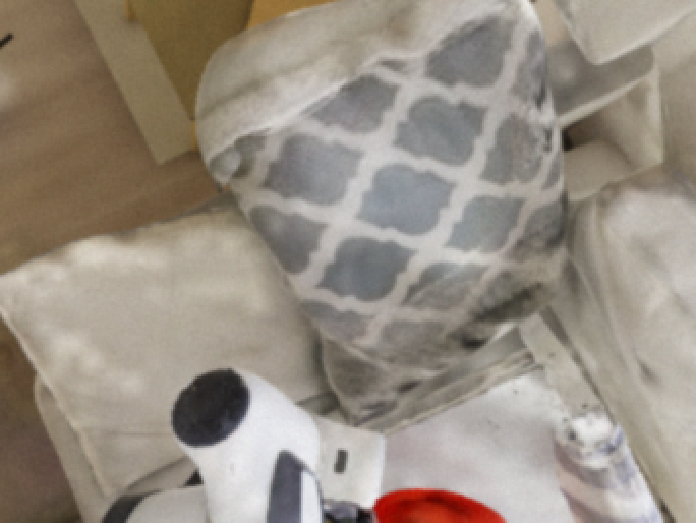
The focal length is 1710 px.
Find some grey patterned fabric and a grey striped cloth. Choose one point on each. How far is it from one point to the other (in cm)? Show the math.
Grey patterned fabric: at (414, 84), depth ~ 182.6 cm
Grey striped cloth: at (597, 481), depth ~ 153.4 cm
Offset across the image ~ 39.8 cm
Depth offset = 182.6 - 153.4 = 29.2 cm
Total distance = sqrt(offset across the image**2 + depth offset**2) = sqrt(39.8**2 + 29.2**2) = 49.4 cm
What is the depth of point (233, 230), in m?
1.840
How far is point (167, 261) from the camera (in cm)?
183.1
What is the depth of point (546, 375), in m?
1.767
